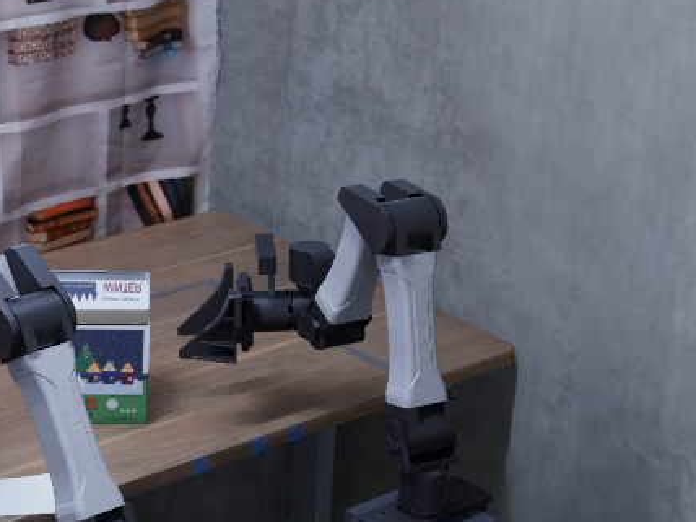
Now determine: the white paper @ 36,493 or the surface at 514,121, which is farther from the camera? surface at 514,121
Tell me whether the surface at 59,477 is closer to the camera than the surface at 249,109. Yes
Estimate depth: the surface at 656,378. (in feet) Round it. 10
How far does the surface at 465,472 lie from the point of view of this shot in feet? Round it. 11
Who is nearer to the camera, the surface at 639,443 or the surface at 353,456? surface at 639,443
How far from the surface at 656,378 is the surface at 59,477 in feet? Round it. 3
